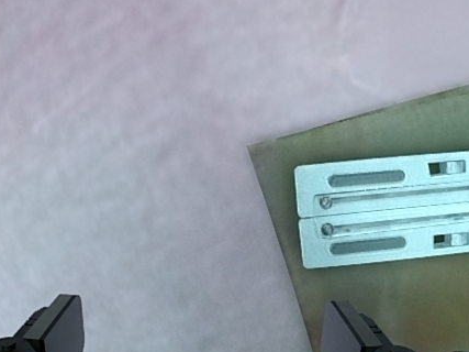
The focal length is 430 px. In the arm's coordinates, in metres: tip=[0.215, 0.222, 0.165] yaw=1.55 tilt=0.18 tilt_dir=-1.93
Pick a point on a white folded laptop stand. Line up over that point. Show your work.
White folded laptop stand: pixel (467, 210)
Going straight down, the gripper lands at: (238, 247)
Offset right in the picture ≈ 0.139 m
Offset up in the picture ≈ 0.034 m
Picture right, in the arm's axes = (cos(yaw), sin(yaw)) = (cos(1.55), sin(1.55)) = (0.021, 1.000)
Picture up, in the arm's axes = (-sin(yaw), cos(yaw)) = (-1.000, 0.021)
Move = offset right × picture right + offset up × picture up = 0.139 × (0.021, 1.000) + 0.034 × (-1.000, 0.021) = (-0.031, 0.140) m
Goal = tip + move = (0.215, 0.222) + (-0.031, 0.140) = (0.184, 0.362) m
Length of the move = √((-0.031)² + 0.140²) = 0.143 m
Lined up before the move (within 0.02 m)? 0.143 ≥ 0.02, so no
